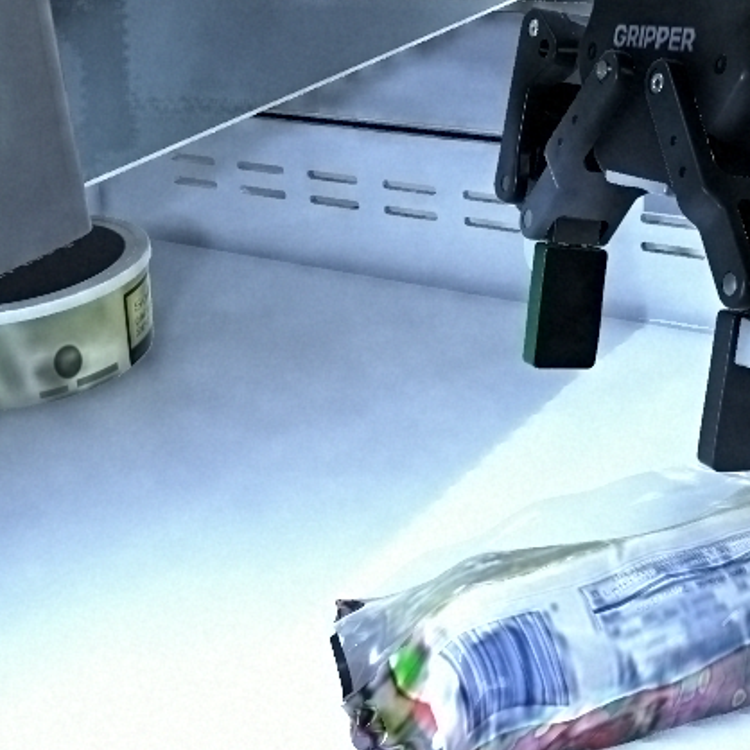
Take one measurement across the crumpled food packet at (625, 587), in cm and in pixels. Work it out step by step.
Real size ≈ 6.5 cm
Edge pixels: (596, 488), (667, 730)
Size in the image = sqrt((667 - 596)^2 + (730 - 488)^2) = 252 px
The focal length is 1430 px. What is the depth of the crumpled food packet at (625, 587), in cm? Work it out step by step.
Distance = focal length * real size / size in the image = 1430 * 6.5 / 252 = 36.9 cm
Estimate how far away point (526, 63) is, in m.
0.421
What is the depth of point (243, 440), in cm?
53.8
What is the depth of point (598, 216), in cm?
41.5
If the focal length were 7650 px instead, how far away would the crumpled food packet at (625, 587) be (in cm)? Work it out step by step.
Distance = focal length * real size / size in the image = 7650 * 6.5 / 252 = 197.3 cm
